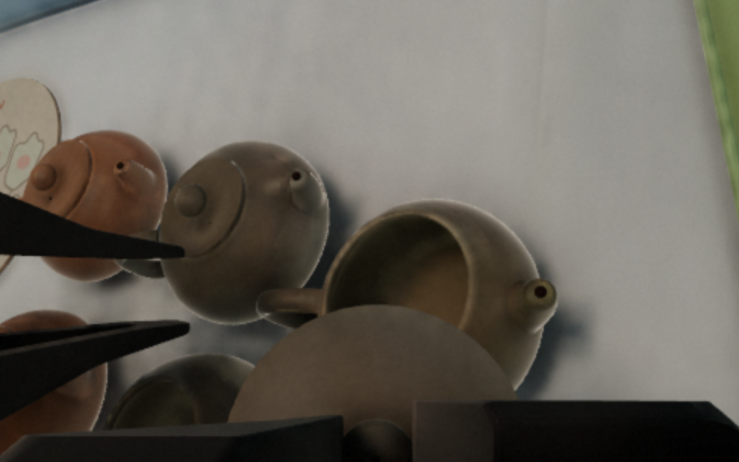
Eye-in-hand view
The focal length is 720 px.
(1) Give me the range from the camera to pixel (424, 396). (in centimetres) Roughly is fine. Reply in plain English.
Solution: The photo places pixel (424, 396) at a depth of 13 cm.
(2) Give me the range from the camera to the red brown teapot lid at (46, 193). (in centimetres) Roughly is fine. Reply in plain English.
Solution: The photo places the red brown teapot lid at (46, 193) at a depth of 36 cm.
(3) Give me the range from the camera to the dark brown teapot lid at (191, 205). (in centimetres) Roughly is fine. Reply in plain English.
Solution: The photo places the dark brown teapot lid at (191, 205) at a depth of 29 cm.
